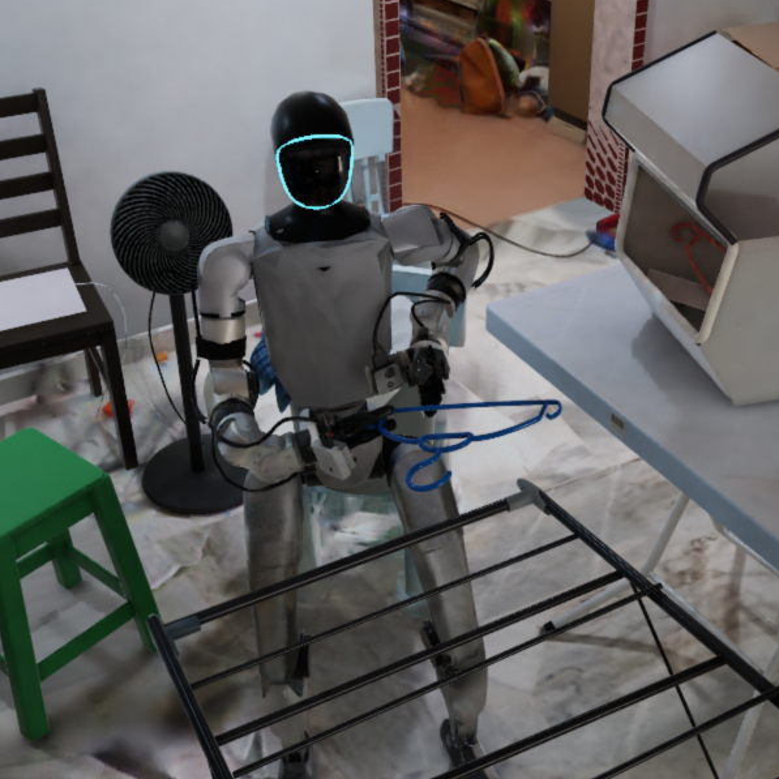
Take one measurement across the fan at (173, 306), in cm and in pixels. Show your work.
True size: about 82.7 cm
Opposite edges: (168, 170), (182, 513)
Apparent size = sqrt((182 - 168)^2 + (513 - 170)^2) = 343 px
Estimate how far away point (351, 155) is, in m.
1.643
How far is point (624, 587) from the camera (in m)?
2.433
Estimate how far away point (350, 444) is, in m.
1.650
